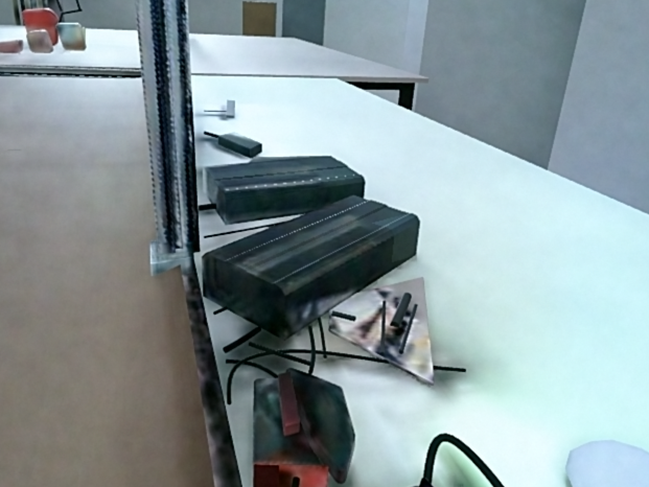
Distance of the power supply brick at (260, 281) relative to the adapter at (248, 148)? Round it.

61 centimetres

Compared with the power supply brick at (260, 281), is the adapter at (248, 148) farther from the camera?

yes

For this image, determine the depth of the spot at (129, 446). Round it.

38 centimetres

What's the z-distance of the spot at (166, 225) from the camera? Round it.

61 centimetres

